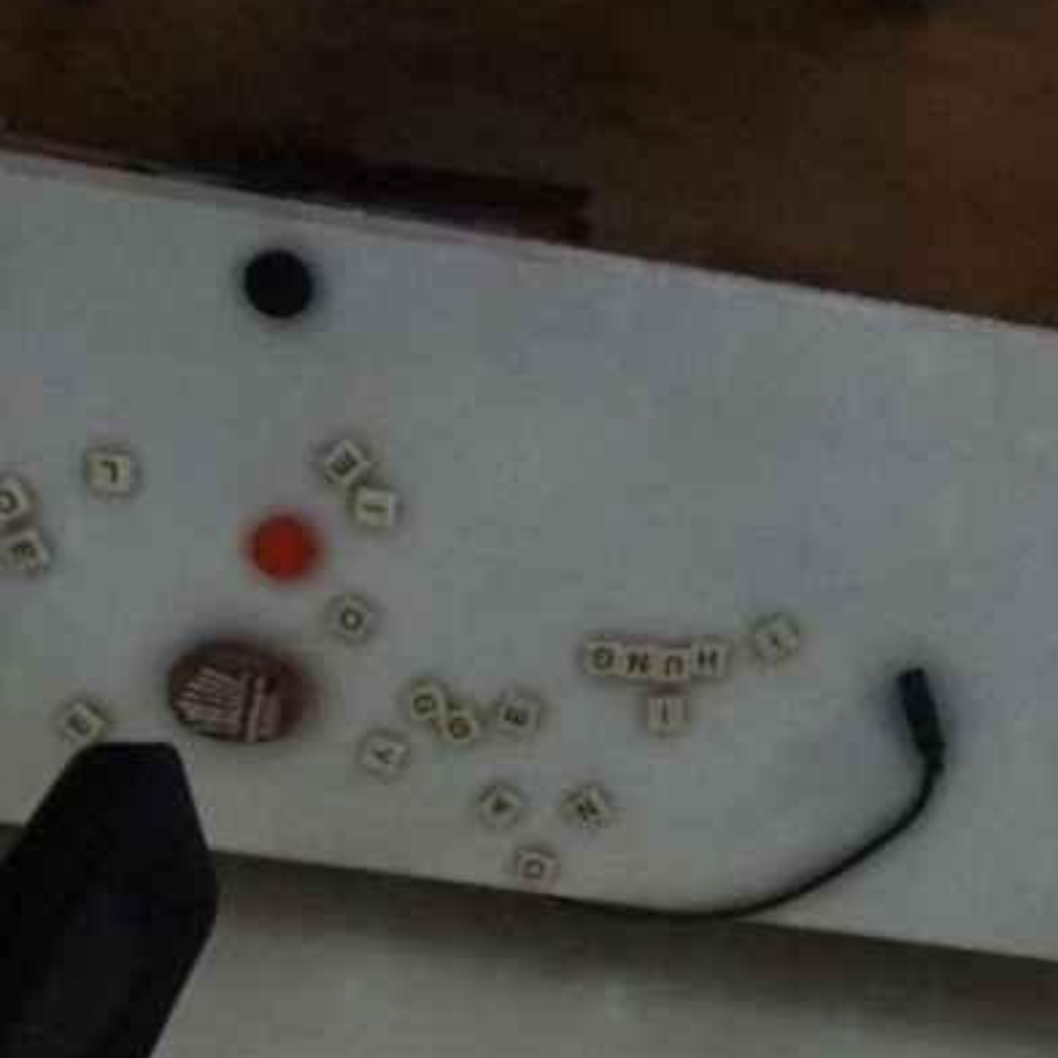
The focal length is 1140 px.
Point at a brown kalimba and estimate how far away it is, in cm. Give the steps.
Pixel: (209, 705)
Opposite edges: (167, 676), (307, 711)
Size in pixels = √((307 - 167)² + (711 - 676)²) = 144 px
Real size ≈ 7.4 cm
Depth = focal length × real size / size in pixels = 1140 × 7.4 / 144 = 58.6 cm
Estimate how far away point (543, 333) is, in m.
0.571
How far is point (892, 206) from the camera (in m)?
1.153
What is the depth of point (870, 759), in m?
0.646
